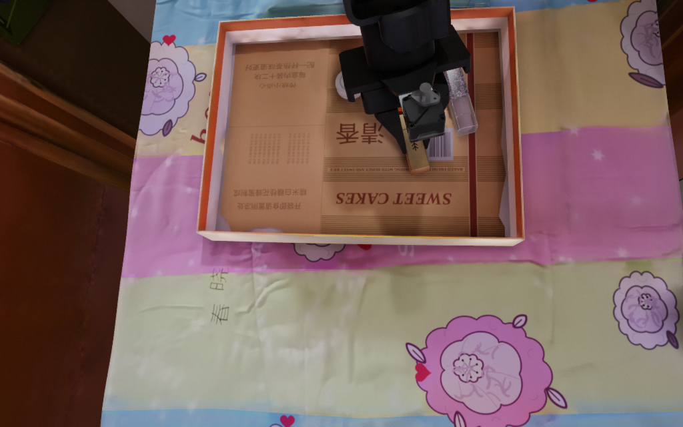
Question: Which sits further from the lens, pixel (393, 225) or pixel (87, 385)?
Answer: Probably pixel (87, 385).

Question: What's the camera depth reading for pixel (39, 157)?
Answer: It's about 27 in away.

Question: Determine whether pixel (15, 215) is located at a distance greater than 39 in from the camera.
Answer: No.

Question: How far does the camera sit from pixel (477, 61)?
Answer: 18 in or so.

